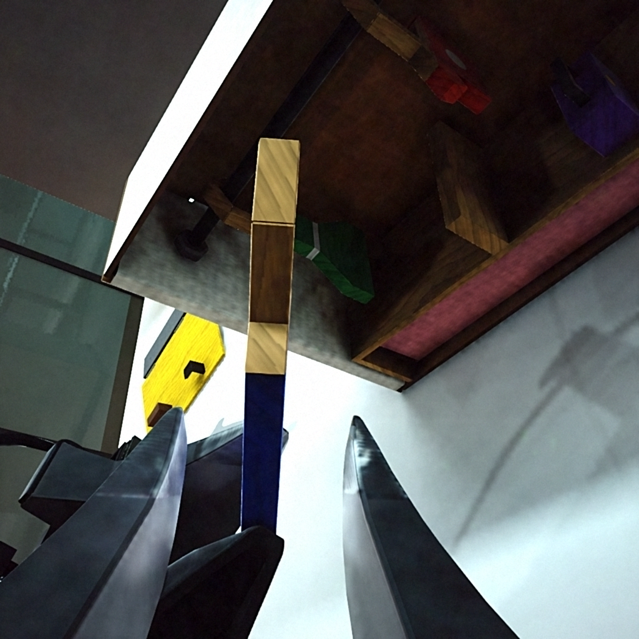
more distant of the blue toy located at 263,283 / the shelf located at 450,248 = the shelf
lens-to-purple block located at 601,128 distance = 197 mm
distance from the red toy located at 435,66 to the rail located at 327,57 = 37 mm
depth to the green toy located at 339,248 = 277 mm
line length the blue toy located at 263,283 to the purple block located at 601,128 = 149 mm
